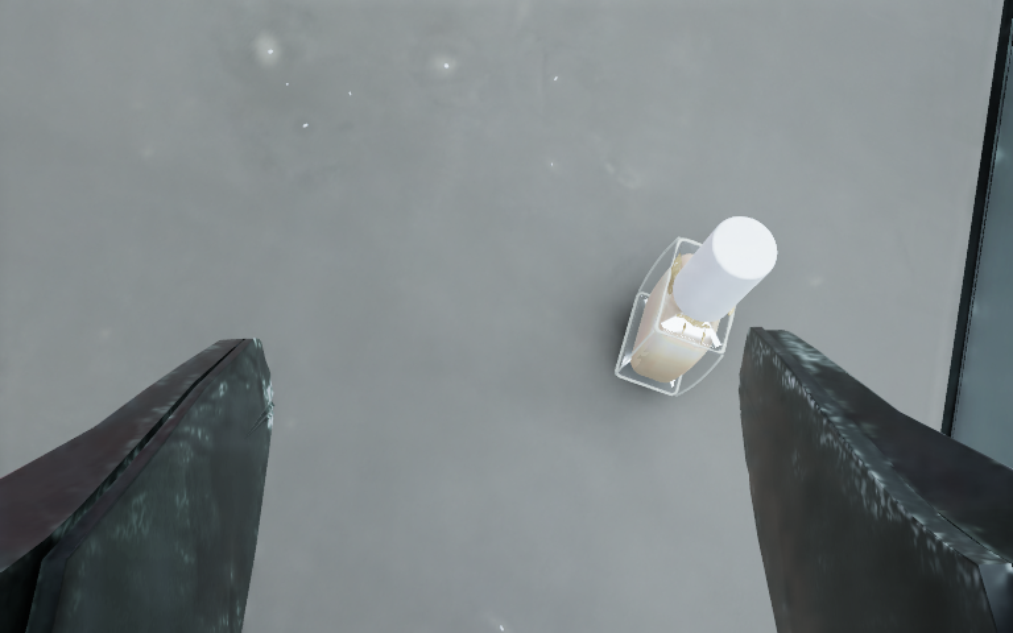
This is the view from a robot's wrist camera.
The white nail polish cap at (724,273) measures 1.5 centimetres across.
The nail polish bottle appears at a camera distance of 28.0 centimetres.
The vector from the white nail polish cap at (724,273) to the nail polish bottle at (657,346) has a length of 3.5 centimetres.
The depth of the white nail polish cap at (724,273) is 25.1 centimetres.
